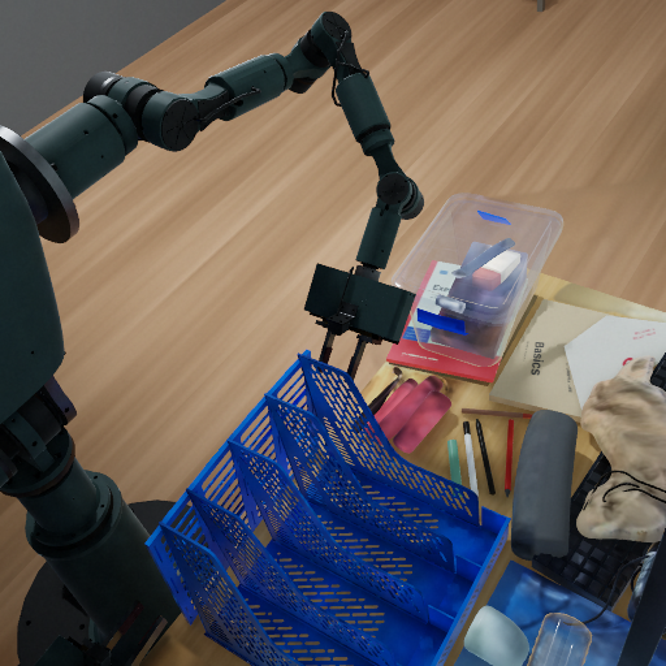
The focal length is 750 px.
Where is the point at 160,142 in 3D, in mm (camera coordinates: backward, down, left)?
(-1004, -255, 230)

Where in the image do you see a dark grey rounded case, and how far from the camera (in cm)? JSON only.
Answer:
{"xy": [532, 524], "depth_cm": 99.5}

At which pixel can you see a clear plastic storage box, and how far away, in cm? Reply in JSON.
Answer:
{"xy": [470, 342], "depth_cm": 122.0}

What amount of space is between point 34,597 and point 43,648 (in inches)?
4.72

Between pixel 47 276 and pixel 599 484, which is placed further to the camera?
pixel 599 484

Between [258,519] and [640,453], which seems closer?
[640,453]

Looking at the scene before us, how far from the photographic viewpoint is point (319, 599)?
103.9 centimetres

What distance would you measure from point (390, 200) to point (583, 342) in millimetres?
430

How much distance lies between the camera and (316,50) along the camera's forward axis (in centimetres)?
119.2

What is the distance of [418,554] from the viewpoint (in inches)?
41.62

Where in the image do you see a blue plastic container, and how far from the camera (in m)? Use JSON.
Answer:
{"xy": [406, 623], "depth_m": 0.998}

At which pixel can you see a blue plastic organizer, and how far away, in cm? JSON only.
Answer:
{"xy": [251, 509], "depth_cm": 108.4}

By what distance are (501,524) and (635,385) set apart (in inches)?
12.48

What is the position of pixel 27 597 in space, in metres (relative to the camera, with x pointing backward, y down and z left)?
(-1.589, 0.560, 0.645)

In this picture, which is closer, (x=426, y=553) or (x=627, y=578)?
(x=627, y=578)

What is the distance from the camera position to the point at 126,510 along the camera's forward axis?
1265 millimetres

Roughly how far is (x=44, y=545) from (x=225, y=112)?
0.725m

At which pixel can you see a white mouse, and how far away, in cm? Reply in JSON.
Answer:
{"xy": [497, 628], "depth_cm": 92.0}

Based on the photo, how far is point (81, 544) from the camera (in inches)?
46.53

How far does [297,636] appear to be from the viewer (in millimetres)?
1007

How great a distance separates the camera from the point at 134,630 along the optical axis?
53.97 inches

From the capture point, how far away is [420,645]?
975mm
